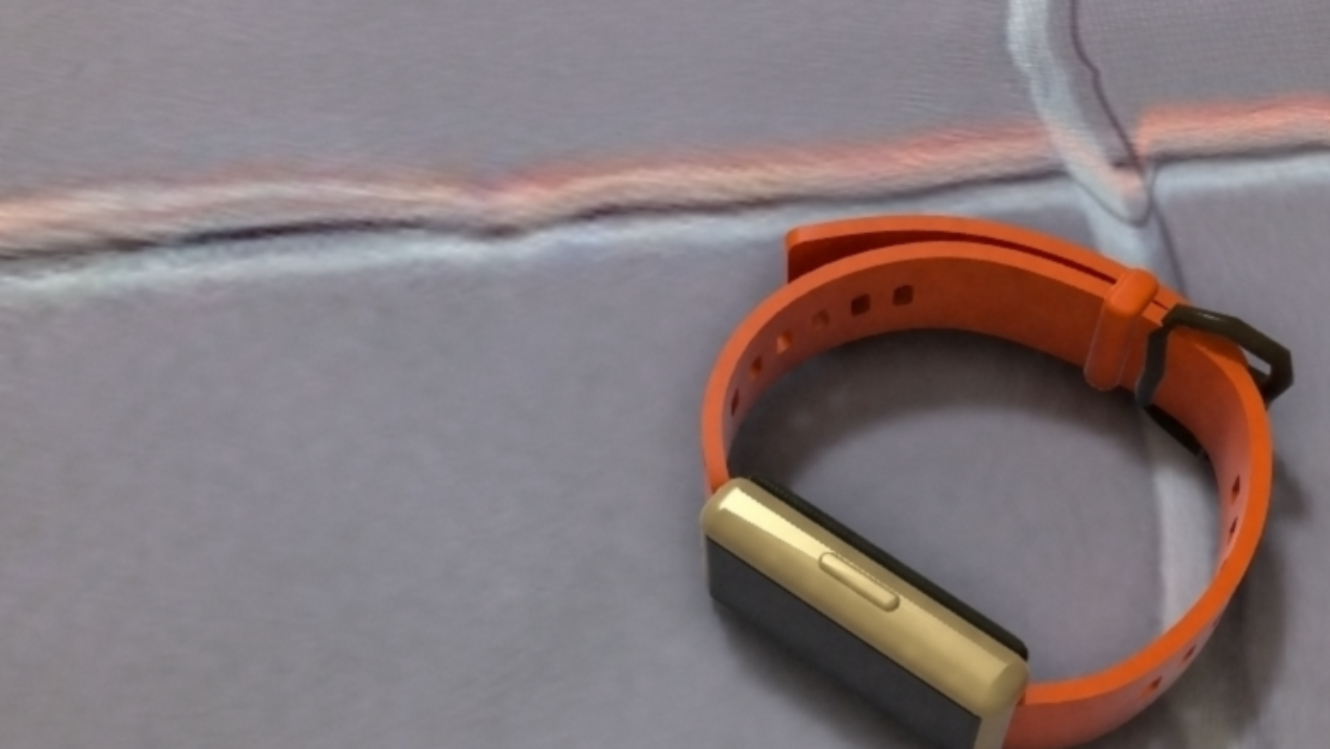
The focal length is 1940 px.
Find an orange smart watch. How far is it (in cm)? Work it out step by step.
Pixel: (961, 707)
Opposite edges: (724, 347), (1225, 606)
Size in the image = √((1225 - 724)² + (606 - 347)²) = 564 px
Real size ≈ 6.8 cm
Distance from the camera = focal length · real size / size in the image = 1940 · 6.8 / 564 = 23.4 cm
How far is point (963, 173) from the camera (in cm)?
27.7
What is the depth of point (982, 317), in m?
0.259
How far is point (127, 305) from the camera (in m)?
0.274
